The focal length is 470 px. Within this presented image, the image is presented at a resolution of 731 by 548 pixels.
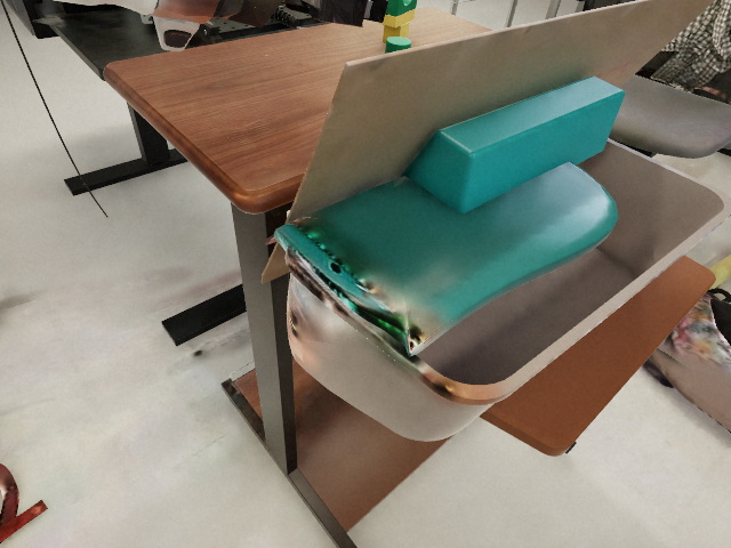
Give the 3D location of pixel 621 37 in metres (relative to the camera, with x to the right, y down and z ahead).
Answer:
(0.274, -0.253, 0.501)

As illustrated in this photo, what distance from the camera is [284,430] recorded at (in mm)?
797

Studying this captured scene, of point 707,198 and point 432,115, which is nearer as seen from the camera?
point 432,115

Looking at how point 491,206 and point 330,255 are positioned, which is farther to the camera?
point 491,206

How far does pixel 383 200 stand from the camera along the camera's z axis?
0.43 metres

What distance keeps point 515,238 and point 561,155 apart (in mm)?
148

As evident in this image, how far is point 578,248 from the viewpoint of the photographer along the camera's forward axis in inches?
15.98

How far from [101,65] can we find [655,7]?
694 mm

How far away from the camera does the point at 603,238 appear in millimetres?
426

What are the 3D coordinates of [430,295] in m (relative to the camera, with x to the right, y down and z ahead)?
(0.048, 0.016, 0.349)

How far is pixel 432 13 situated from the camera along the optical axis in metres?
0.85

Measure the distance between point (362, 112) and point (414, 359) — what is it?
17.3 cm

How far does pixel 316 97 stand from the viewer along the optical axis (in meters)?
0.56

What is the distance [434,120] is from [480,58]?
0.06 m

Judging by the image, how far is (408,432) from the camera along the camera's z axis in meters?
0.40

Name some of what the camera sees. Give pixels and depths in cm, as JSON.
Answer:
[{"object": "teal block", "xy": [464, 169], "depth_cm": 40.0}]

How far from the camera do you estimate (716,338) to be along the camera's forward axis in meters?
1.23

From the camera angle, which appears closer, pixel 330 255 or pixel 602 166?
pixel 330 255
